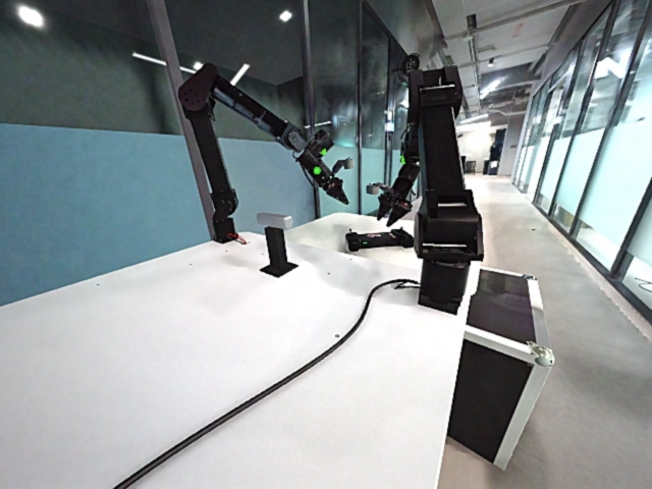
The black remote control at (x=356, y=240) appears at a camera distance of 26.5 inches.
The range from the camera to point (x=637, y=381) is 36.8 inches.
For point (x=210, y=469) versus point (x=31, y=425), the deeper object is point (x=31, y=425).
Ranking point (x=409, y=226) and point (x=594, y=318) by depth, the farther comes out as point (x=594, y=318).
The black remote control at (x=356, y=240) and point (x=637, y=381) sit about 56.2 inches from each other.
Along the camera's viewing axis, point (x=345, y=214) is 47.3 inches out.
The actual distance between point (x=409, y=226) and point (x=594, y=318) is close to 56.2 inches.
